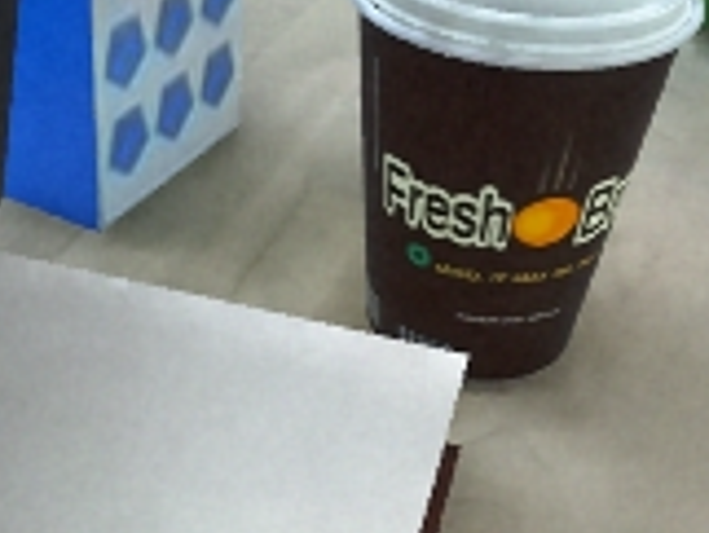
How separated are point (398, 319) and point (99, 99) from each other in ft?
0.377

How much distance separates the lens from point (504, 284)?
1.177 feet

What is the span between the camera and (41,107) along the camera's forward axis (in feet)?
1.359

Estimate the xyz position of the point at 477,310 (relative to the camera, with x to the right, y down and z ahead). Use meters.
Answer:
(0.032, 0.012, 0.365)

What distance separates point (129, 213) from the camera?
442mm

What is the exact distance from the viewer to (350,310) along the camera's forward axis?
407 mm

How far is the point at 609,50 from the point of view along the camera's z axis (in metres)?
0.312

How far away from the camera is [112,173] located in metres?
0.425

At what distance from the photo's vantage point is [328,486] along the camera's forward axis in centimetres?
29.2

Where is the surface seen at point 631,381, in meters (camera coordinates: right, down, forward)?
(0.078, 0.033, 0.390)

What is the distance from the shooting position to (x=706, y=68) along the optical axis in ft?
1.865
